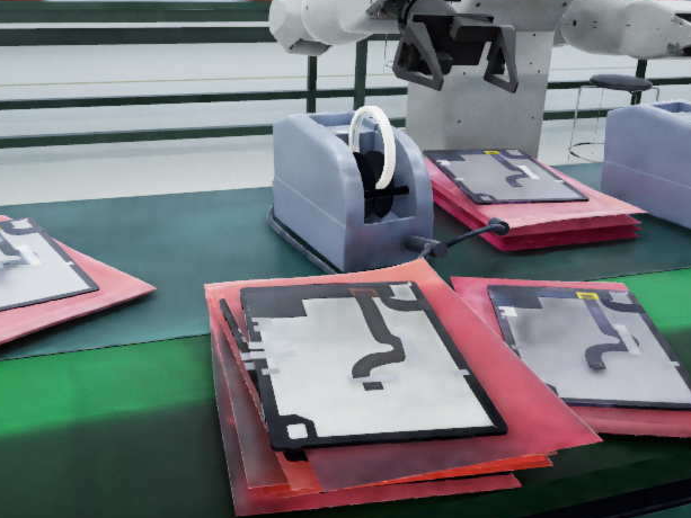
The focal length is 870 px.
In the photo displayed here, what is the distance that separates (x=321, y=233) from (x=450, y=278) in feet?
0.492

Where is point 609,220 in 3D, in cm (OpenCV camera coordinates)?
(32.3, -4.8, 106.4)

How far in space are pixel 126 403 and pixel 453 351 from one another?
26.3 centimetres

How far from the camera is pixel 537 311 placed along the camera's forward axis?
2.813 feet

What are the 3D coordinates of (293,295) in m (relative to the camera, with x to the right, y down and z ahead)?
(-0.043, 0.030, 0.719)

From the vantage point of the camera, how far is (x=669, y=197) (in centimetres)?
112.2

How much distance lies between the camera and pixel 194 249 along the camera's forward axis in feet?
3.237

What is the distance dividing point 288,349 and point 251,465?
0.113 meters

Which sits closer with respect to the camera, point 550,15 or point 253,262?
point 253,262

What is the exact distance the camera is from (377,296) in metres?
0.723

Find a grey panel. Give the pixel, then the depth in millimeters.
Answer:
(516,186), 1126 millimeters

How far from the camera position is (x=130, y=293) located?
0.847 m

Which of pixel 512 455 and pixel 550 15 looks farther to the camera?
pixel 550 15

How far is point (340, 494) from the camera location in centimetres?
58.8

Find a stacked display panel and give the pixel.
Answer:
(417, 390)

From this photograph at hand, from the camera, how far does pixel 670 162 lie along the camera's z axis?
1112 mm

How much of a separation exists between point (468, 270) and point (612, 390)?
275mm

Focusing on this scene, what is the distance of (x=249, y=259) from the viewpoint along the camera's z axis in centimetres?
96.7

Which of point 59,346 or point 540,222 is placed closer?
point 59,346
